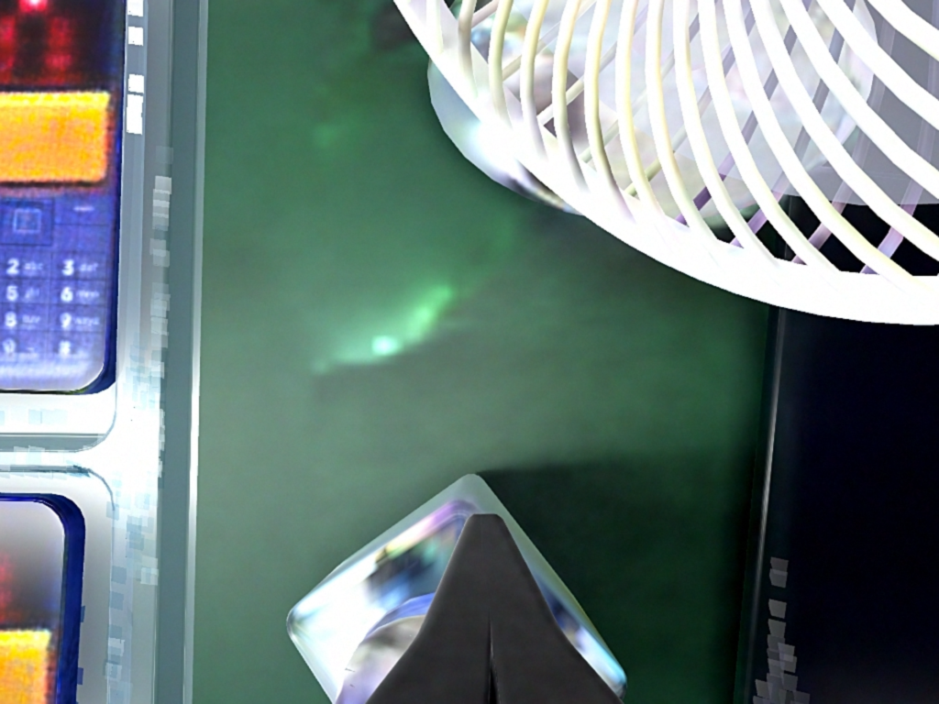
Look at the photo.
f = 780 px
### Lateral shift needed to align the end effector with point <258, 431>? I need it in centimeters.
Left: 6.9 cm

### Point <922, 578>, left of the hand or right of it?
Right

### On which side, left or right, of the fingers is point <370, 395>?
Left

